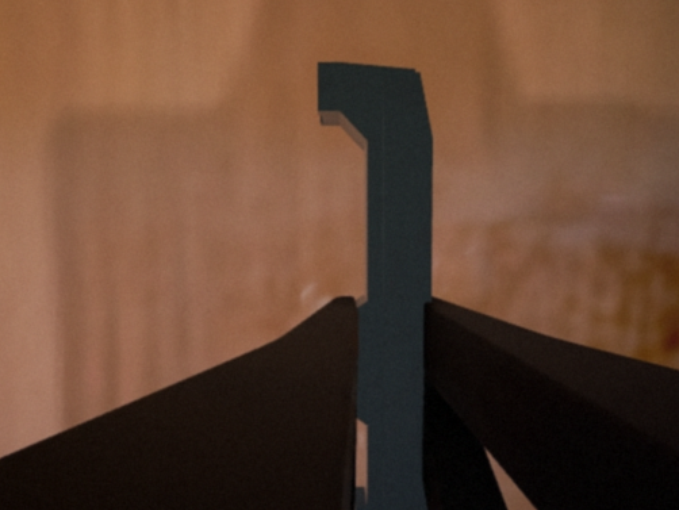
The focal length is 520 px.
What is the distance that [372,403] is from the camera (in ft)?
0.244

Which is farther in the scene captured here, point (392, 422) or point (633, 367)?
point (392, 422)

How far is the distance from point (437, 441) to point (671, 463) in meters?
0.047

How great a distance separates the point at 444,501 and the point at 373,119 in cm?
4.9

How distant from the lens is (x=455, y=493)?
0.062 metres

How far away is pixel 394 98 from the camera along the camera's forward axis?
7.1cm

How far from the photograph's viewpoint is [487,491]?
0.204ft

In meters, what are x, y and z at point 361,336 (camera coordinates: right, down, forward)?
(0.003, 0.012, 0.075)

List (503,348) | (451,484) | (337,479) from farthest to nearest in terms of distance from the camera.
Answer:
(451,484) → (503,348) → (337,479)

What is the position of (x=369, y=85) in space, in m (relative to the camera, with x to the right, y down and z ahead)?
(0.004, -0.023, 0.072)

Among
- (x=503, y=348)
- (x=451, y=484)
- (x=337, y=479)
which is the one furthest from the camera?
(x=451, y=484)

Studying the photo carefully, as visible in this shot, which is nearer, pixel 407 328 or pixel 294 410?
pixel 294 410

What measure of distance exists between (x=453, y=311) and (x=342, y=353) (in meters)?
0.025

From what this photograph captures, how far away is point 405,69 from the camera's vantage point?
72mm

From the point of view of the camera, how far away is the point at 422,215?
7.1 cm

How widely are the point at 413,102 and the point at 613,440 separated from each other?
5.4 cm

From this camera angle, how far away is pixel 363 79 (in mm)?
72

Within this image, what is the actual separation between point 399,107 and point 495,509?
0.169 feet

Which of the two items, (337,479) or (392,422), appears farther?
(392,422)

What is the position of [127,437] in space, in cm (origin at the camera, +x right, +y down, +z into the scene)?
(-1.0, 0.8, 2.4)

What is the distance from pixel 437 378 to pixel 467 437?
1.1cm

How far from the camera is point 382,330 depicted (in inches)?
2.90

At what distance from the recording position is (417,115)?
0.071 metres
